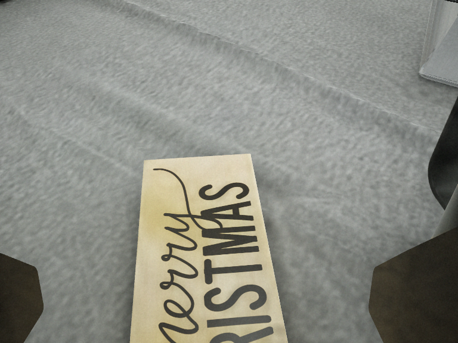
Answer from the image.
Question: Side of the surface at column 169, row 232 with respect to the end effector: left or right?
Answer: Left.

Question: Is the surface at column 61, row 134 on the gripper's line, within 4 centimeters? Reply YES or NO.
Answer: NO.

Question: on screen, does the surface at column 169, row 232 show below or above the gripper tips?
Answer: Above.

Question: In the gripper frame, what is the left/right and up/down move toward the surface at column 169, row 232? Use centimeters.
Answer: Left 1.8 centimeters and down 2.2 centimeters.

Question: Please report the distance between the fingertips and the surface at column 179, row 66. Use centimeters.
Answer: About 24.0 centimeters.

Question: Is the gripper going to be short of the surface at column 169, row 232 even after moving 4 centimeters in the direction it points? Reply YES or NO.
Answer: YES.

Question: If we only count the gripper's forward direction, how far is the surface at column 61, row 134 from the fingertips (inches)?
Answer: About 6.3 inches.

